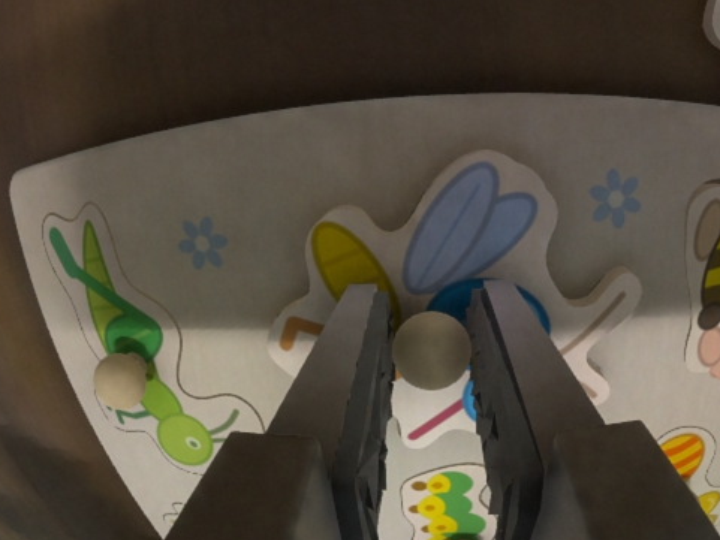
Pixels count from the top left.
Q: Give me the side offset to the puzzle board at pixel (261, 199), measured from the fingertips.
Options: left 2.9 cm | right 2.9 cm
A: left 2.9 cm
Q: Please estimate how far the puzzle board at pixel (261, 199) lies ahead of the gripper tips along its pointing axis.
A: 0.8 cm
